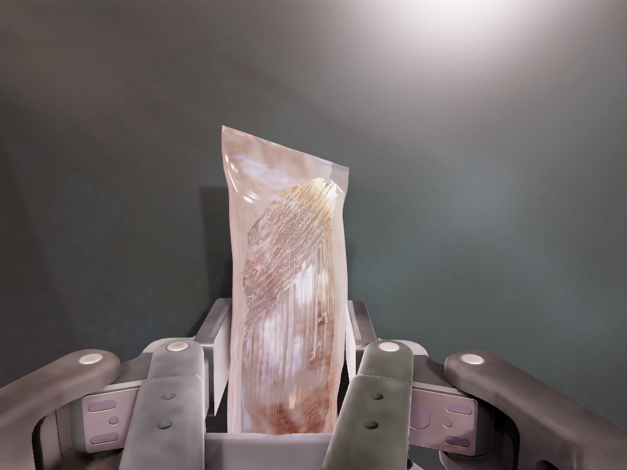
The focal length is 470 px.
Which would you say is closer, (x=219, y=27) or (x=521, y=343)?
(x=219, y=27)

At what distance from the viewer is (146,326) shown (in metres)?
0.19

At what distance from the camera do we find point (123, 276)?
182mm

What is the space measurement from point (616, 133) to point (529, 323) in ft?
0.26

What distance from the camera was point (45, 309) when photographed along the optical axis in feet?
0.60

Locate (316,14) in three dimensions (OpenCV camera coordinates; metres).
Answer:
(0.001, -0.078, 0.167)

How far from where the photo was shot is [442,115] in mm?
174

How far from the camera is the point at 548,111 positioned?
174 millimetres

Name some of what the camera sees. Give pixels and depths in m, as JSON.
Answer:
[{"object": "wrapped snack bar", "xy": [305, 208], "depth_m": 0.140}]

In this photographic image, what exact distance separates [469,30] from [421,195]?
0.199 ft

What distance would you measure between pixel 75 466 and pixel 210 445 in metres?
0.04

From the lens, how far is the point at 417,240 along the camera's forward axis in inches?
7.16

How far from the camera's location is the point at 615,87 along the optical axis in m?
0.17

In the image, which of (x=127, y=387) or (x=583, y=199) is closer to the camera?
(x=127, y=387)

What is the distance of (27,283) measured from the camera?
0.18m

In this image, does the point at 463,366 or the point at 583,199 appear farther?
the point at 583,199

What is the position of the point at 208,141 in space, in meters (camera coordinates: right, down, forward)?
(-0.038, -0.034, 0.174)

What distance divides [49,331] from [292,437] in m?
0.14
